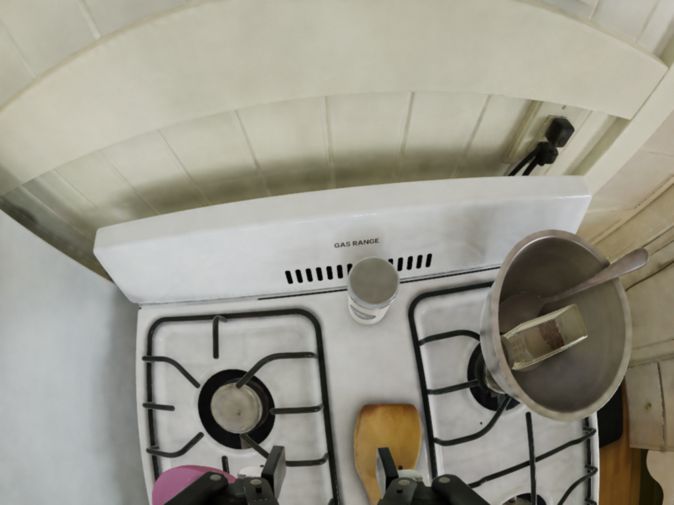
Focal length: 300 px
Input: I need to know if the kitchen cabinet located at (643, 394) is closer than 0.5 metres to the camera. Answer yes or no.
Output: No
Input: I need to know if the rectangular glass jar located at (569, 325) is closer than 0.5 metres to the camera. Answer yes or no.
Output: Yes
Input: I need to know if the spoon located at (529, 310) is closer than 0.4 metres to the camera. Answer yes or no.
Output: Yes
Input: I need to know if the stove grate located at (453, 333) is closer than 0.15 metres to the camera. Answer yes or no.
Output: No
